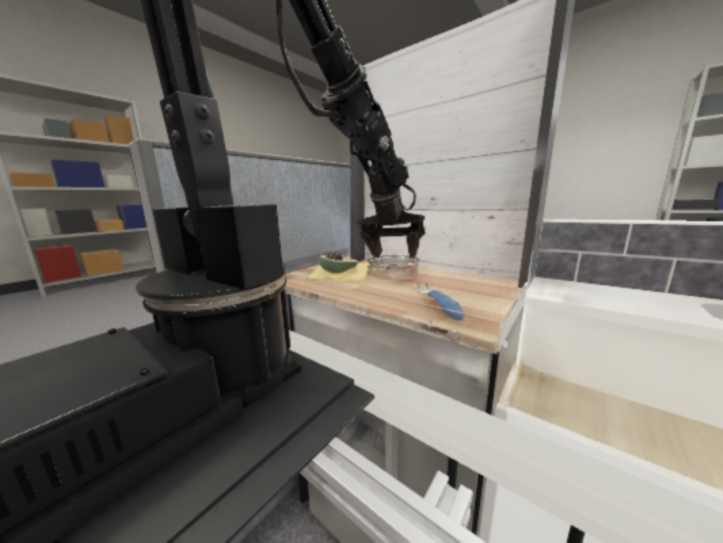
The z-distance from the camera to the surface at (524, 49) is 41.5 cm.
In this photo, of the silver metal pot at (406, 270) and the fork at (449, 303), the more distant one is the silver metal pot.
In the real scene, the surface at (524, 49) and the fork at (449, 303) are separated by 39.3 cm, point to point.
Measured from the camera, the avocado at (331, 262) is 48.7 cm away.
